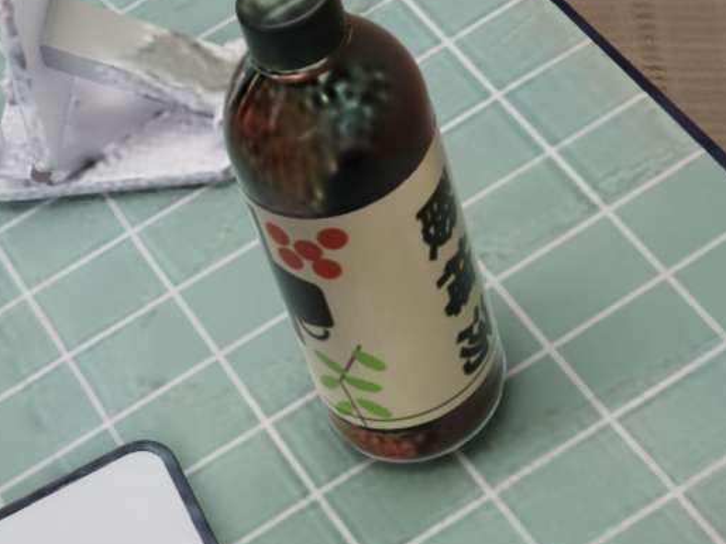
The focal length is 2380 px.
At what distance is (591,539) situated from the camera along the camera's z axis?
74.9cm

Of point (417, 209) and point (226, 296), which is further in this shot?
point (226, 296)

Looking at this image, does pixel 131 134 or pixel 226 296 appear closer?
pixel 226 296

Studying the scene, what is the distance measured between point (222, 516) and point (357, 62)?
0.187 metres

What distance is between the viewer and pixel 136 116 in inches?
36.16

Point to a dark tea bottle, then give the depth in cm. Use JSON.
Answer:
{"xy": [406, 247], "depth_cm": 71.1}

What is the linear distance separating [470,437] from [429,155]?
121mm

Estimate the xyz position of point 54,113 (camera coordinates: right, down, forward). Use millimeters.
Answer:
(-116, -60, 897)

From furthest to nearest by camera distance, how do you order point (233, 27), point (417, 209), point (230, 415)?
point (233, 27) > point (230, 415) > point (417, 209)

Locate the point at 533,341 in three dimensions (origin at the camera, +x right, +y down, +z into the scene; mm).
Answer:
(58, 24, 806)

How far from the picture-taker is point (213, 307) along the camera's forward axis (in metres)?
0.856

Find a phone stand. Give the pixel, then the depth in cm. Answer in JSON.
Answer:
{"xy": [71, 138], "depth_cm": 92.0}

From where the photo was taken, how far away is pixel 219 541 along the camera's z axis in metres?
0.789

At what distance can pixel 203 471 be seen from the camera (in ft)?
2.654

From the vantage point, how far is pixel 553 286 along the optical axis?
2.688 ft

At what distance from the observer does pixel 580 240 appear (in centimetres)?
82.9

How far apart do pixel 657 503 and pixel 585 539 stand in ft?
0.083

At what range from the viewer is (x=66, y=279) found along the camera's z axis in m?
0.885

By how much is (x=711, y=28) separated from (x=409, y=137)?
897 mm
